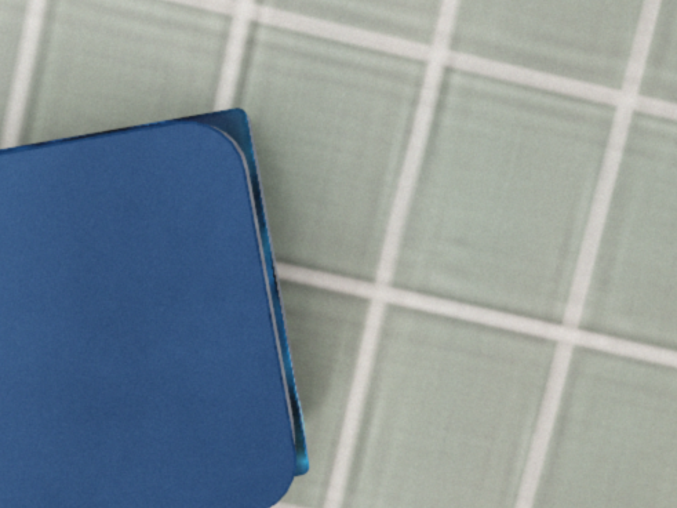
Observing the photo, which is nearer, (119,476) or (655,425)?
(119,476)

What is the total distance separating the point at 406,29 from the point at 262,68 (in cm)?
2.9

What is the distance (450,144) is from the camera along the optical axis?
25.4 centimetres

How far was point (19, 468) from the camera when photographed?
19.3cm

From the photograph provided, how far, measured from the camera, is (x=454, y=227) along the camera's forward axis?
25.5cm

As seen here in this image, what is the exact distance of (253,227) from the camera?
0.629 ft

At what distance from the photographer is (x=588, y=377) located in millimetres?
259

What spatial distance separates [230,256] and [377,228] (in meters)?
0.067

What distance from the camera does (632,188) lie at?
256 millimetres

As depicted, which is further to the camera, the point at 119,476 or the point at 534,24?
the point at 534,24

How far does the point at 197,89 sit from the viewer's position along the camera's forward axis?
0.250 m

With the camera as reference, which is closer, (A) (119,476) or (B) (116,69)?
(A) (119,476)

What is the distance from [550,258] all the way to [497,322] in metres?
0.016

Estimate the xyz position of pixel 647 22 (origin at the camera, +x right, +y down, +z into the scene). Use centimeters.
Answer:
(6.0, -4.5, 25.4)

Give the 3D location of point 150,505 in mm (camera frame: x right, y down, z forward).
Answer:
(-28, 38, 194)

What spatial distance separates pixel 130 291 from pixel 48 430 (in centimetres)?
2.4

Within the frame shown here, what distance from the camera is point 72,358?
19.2cm
